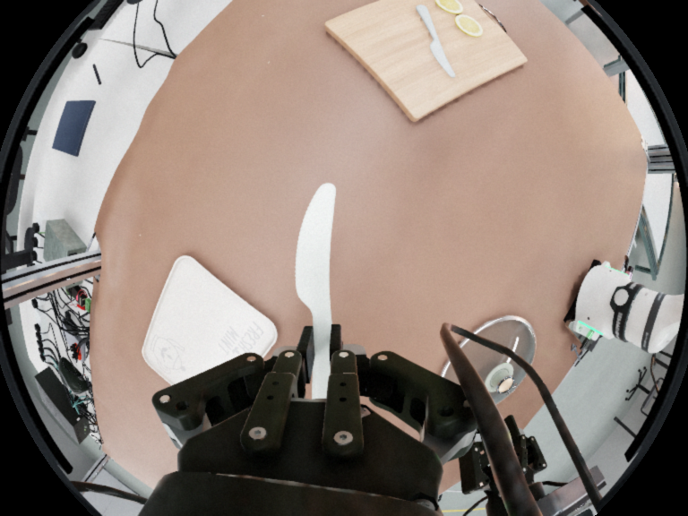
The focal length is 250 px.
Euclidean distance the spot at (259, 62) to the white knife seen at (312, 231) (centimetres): 37.4
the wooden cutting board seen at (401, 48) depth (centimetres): 29.4
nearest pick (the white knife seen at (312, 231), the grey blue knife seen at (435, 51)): white knife
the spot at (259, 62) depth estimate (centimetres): 31.0
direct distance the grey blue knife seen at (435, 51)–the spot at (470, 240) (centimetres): 32.8
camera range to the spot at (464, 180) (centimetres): 35.3
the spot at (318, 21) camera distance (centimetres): 29.7
